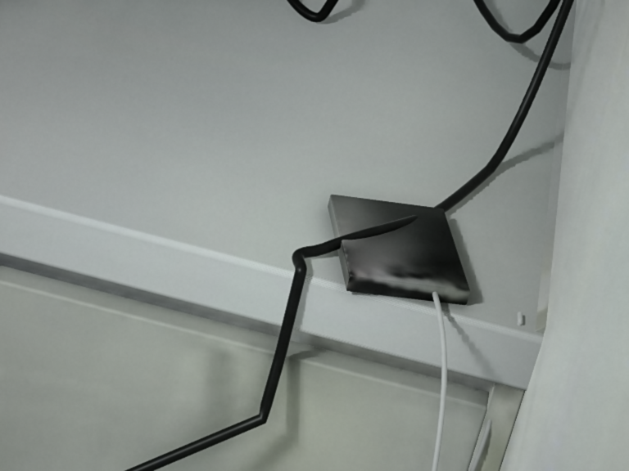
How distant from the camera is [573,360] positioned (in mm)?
946

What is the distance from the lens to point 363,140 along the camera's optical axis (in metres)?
1.275

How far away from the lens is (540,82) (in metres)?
1.282

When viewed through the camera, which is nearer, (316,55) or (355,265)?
(355,265)

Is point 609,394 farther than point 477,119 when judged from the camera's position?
No

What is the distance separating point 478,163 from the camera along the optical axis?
128.0 centimetres

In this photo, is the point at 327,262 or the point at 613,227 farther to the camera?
the point at 327,262

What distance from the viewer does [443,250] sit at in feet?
3.789

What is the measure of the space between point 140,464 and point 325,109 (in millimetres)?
284

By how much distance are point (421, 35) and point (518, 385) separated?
0.378 metres

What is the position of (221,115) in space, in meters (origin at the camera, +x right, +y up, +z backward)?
(-0.059, 0.076, -1.263)

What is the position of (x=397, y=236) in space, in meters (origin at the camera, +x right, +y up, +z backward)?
(0.048, -0.001, -1.158)

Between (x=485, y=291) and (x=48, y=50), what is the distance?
0.341 meters

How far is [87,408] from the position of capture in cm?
119.1

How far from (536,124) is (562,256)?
0.233m

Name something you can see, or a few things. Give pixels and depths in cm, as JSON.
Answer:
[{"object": "flat black box", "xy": [415, 252], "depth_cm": 114.7}]

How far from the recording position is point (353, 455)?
117.9cm

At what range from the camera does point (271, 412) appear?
117.2cm
